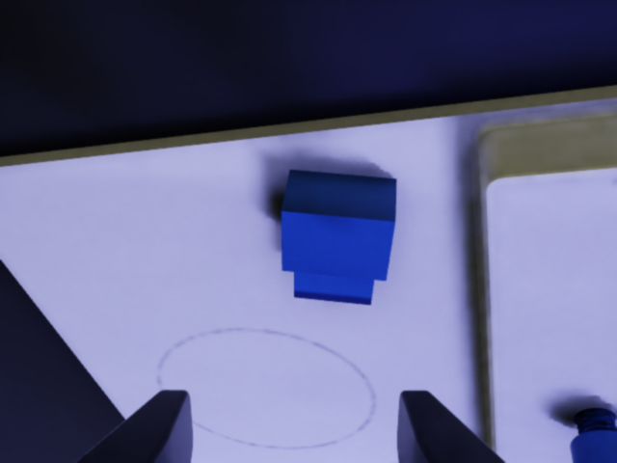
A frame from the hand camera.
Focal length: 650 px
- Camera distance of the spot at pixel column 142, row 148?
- Approximately 12.8 centimeters.
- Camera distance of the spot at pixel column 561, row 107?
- Approximately 10.9 centimeters.
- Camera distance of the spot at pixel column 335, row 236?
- Approximately 12.0 centimeters.
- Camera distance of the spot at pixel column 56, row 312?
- Approximately 16.9 centimeters.
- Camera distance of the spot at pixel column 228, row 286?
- Approximately 15.3 centimeters.
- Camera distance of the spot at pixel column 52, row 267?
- Approximately 15.6 centimeters.
